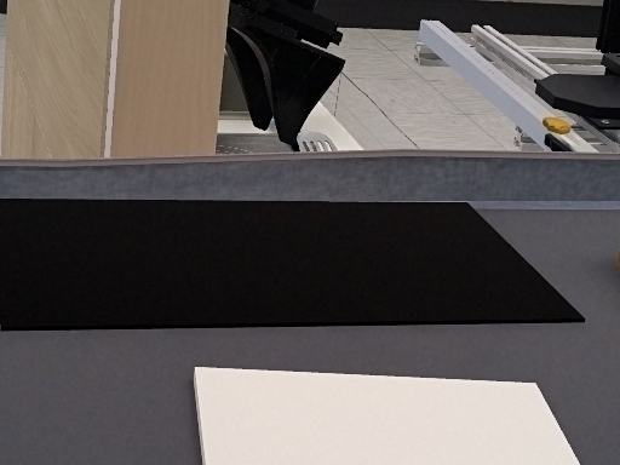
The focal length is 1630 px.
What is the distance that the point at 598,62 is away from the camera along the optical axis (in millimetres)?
1719

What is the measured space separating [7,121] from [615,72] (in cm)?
61.4

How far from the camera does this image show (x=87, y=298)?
750mm

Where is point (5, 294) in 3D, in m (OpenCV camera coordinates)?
(-0.139, 0.028, 0.744)

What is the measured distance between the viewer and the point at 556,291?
82.2 cm

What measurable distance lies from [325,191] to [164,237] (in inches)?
6.07

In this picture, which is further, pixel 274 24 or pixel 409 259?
pixel 274 24

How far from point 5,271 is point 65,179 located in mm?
151

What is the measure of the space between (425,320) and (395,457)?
0.148 m

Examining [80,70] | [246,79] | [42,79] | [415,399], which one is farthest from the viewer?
[42,79]

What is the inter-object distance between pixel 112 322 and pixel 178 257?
0.089 meters

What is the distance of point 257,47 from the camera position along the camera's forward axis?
122.1cm

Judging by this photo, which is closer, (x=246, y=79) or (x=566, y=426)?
(x=566, y=426)

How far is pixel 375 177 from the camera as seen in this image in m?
0.964

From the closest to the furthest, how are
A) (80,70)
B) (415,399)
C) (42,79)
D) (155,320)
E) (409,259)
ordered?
(415,399), (155,320), (409,259), (80,70), (42,79)

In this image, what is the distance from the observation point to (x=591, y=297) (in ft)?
2.705

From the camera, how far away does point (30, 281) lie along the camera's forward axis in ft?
2.498

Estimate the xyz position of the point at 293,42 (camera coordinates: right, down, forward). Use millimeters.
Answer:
(-12, -143, 1229)

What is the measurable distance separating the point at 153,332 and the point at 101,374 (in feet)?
0.167

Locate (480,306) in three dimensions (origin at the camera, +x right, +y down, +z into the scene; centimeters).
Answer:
(8.2, 3.6, 79.1)

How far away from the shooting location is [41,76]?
141.2cm

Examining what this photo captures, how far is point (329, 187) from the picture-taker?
37.74 inches
